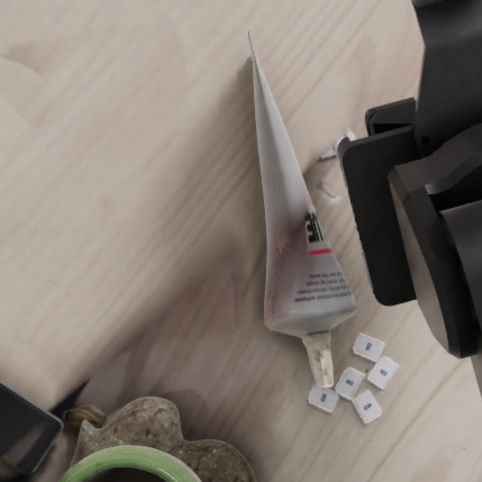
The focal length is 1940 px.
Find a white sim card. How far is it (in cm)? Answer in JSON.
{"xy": [384, 365], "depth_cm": 83.6}
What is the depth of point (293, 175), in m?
0.80
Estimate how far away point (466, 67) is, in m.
0.69
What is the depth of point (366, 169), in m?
0.71
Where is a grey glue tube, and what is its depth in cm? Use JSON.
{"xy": [315, 283], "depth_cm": 79.9}
